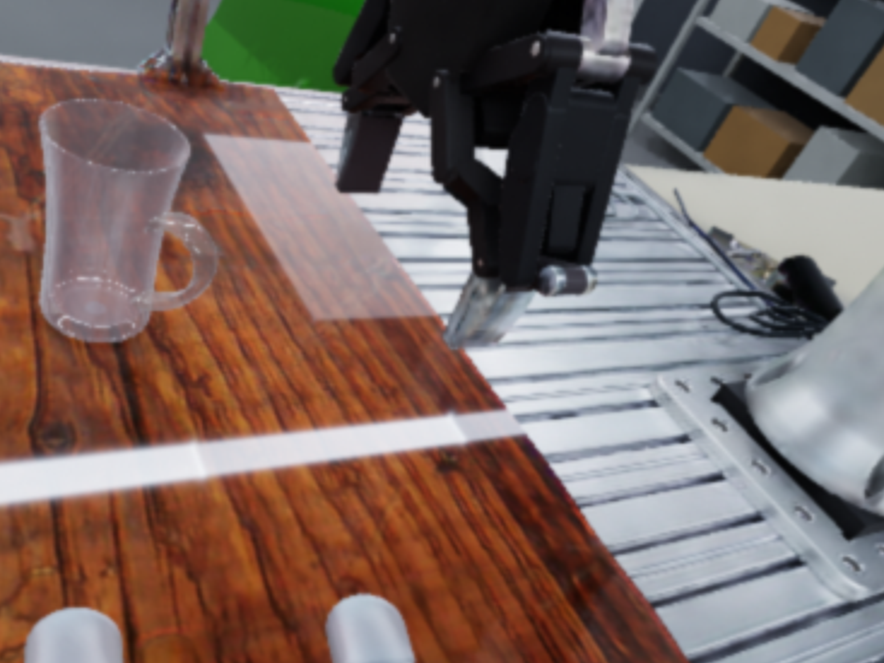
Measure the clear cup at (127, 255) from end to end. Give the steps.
True size ≈ 14.4 cm
Endpoints: (126, 104), (129, 337)
Size in pixels = sqrt((129 - 126)^2 + (337 - 104)^2) = 233 px
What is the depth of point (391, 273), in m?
0.695
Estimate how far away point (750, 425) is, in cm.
64.3
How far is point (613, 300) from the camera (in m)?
0.781
